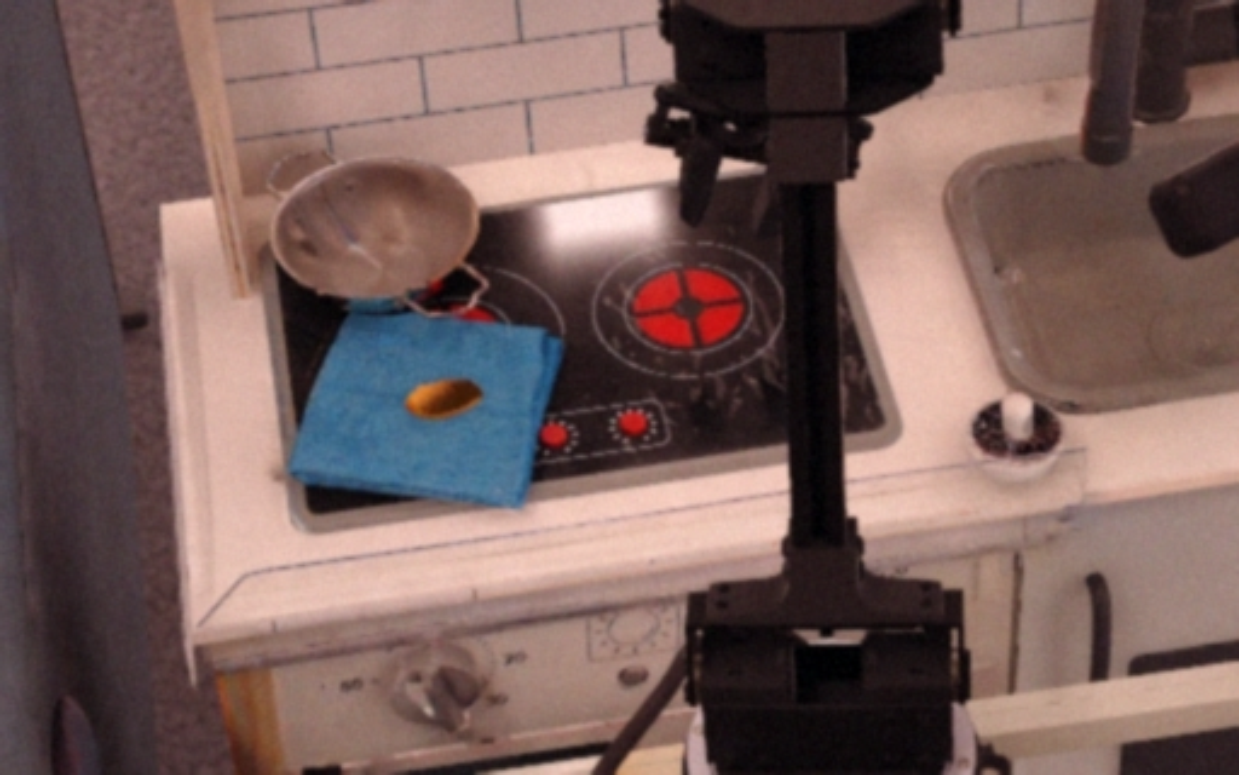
Measure the width of the silver metal pan near [359, 250] from the image. Measure in feet.

0.3 feet

is the oven knob near [441, 698] thinner than 0.3 feet across
Return a boolean.

True

Checking: how far is the oven knob near [441, 698] from my camera right now? Measure in feet.

5.1 feet

